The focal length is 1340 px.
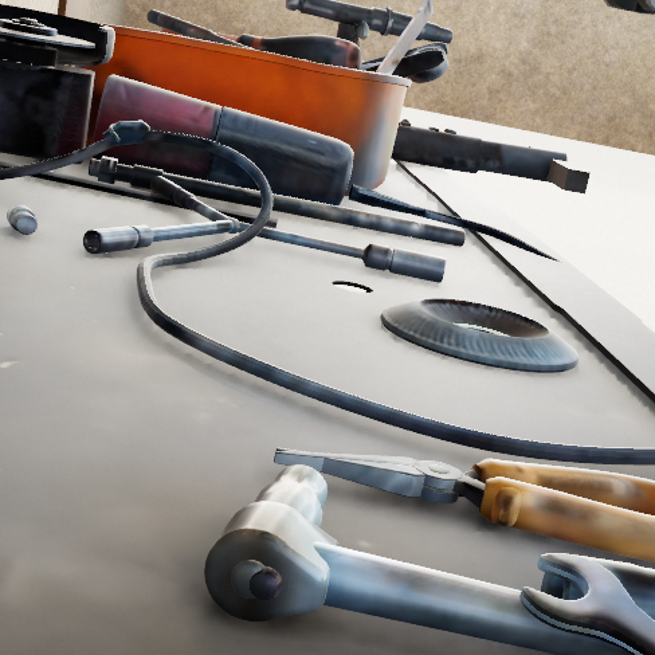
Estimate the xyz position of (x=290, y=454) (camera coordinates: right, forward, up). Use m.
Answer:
(-0.012, 0.445, -0.042)

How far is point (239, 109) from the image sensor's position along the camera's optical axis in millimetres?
1095

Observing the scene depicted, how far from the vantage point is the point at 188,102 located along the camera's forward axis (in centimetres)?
102.8

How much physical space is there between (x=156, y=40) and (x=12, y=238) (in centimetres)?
39.2

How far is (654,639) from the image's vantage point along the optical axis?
32.2 cm

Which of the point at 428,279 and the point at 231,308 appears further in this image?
the point at 428,279

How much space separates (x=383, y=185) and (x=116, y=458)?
86.2 centimetres

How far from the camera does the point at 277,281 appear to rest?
0.76m

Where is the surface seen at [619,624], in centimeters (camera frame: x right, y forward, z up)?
(7.2, 32.5, -7.3)

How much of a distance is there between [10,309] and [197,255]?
0.18m

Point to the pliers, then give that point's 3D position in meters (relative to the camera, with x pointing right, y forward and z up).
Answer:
(650, 506), at (0.115, 0.473, -0.064)

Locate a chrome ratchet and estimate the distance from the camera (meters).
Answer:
(273,576), 0.333 meters

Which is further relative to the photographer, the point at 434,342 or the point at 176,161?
the point at 176,161

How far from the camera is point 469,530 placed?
1.428 feet

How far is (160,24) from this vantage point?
1293 mm

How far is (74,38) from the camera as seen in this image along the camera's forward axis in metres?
1.06

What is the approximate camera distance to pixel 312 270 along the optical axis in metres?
0.81

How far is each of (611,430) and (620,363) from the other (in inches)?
4.48
